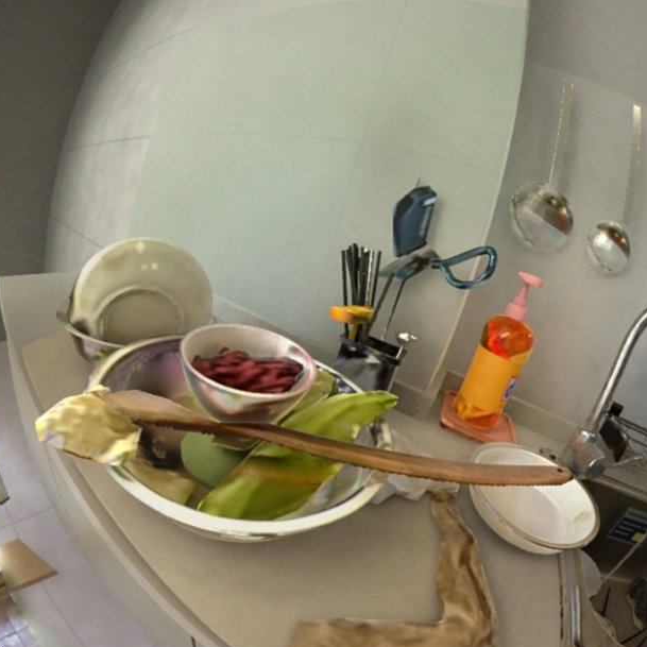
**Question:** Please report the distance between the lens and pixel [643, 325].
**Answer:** 311 mm.

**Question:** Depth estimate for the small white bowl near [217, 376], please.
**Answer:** 230 mm.

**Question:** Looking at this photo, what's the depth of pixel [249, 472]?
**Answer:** 208 mm.

